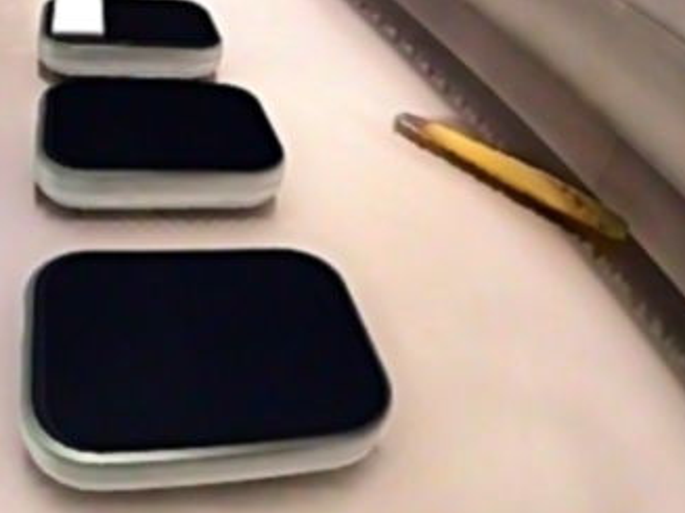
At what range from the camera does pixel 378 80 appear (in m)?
0.191

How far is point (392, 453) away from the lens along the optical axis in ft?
0.305

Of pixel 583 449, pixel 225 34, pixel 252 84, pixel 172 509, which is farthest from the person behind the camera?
pixel 225 34

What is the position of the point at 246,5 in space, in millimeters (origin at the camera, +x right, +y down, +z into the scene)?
(-33, -88, 216)

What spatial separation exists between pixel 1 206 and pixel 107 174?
2.4cm

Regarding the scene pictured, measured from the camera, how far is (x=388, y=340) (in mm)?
110

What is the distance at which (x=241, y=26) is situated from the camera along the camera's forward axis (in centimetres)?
20.0

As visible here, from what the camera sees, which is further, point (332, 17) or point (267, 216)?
point (332, 17)

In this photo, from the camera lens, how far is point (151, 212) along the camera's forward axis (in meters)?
0.119

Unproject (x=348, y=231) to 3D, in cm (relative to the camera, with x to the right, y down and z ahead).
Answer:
(0.1, -0.5, 13.0)

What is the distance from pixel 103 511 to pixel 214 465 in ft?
0.055

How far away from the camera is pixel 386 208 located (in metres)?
0.140

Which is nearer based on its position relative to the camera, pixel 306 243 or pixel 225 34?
pixel 306 243

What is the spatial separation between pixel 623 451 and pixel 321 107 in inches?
4.40

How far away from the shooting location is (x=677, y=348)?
0.418ft

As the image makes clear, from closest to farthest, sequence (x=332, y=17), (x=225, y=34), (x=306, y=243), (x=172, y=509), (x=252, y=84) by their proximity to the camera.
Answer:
1. (x=172, y=509)
2. (x=306, y=243)
3. (x=252, y=84)
4. (x=225, y=34)
5. (x=332, y=17)

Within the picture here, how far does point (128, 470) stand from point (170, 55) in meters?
0.110

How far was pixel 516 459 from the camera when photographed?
97 millimetres

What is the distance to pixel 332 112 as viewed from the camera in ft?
0.551

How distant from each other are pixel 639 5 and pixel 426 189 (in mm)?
63

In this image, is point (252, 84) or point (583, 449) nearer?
point (583, 449)

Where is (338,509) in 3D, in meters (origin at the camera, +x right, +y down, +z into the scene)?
(0.000, 0.034, 0.084)

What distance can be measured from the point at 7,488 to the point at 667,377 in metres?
0.116
